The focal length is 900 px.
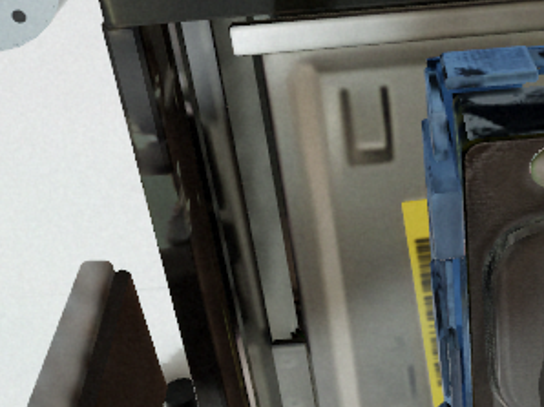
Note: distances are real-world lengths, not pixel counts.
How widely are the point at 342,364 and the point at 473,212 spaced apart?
0.246ft

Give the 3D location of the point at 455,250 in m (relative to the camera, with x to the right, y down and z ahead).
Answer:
(0.035, 0.009, 0.173)

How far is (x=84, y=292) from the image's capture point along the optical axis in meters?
0.118

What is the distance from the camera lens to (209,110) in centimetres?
20.0

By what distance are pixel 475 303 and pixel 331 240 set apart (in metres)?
0.041

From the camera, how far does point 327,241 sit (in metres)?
0.213

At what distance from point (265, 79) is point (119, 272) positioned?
8.0 centimetres

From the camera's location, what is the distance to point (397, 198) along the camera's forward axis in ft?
0.671

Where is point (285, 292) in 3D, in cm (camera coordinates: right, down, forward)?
(0.5, 3.2, 32.6)

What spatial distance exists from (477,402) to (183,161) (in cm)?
8.6

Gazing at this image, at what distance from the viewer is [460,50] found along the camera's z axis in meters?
0.183

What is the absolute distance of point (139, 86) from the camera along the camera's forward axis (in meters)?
0.189

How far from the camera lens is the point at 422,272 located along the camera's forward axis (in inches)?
8.49

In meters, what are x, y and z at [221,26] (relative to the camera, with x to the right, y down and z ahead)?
(-0.014, -0.048, 0.243)

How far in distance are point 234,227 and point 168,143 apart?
1.18 inches

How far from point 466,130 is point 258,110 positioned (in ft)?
0.437

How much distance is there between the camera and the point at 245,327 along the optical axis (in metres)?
0.235

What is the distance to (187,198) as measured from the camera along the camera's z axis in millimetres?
211
